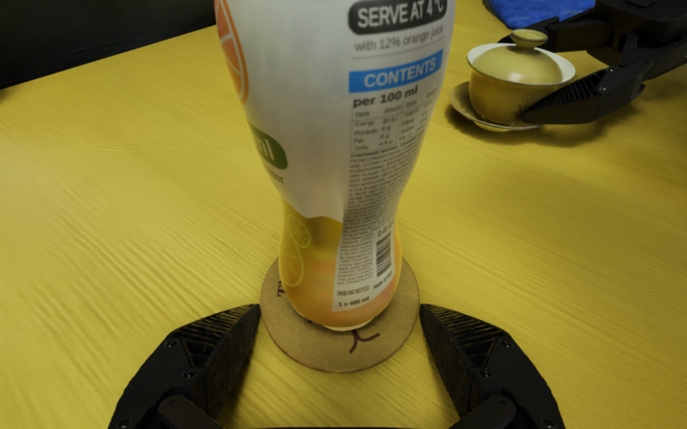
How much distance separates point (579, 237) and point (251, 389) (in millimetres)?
235

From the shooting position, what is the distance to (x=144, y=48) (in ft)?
1.59

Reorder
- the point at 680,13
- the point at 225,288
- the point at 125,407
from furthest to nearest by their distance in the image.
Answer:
the point at 680,13, the point at 225,288, the point at 125,407

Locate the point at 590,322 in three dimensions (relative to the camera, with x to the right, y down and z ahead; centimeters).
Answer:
(14.2, 6.2, 19.4)

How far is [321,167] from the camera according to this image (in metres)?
0.10

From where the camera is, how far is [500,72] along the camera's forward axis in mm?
287

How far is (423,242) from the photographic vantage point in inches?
9.28

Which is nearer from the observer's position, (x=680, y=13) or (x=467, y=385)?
(x=467, y=385)

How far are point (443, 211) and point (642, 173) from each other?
18.6 cm

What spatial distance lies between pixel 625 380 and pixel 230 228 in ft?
0.81

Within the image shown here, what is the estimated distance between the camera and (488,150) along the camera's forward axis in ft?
1.03

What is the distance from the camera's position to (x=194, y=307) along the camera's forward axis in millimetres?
200

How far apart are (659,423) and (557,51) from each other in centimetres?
33.7

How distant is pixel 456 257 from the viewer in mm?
227

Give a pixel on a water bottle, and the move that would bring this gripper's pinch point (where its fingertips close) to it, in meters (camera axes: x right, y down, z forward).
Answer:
(323, 90), offset (-0.003, -0.081, -0.132)

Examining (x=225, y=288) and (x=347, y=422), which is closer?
(x=347, y=422)

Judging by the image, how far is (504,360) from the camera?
13.0 centimetres

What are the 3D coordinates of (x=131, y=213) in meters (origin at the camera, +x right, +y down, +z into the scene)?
(-0.159, -0.001, 0.254)
